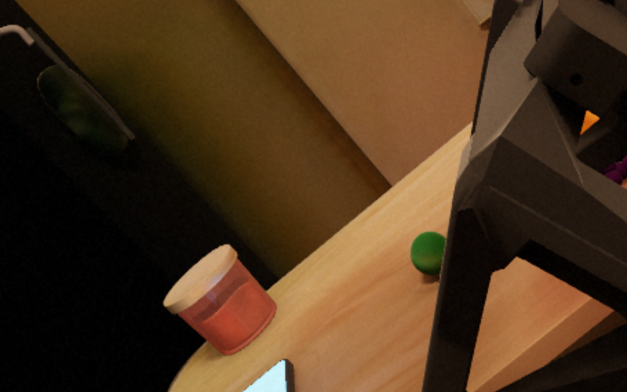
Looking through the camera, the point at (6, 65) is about 1026 millimetres away.
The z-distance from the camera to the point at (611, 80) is 178 millimetres.
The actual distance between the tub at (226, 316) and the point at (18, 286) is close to 331 millimetres.
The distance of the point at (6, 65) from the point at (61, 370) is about 318 millimetres.
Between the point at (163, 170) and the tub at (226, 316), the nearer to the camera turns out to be the tub at (226, 316).
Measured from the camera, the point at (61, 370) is 1047 millimetres away.
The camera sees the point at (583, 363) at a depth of 200 millimetres.
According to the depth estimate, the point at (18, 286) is 1017 millimetres from the camera.
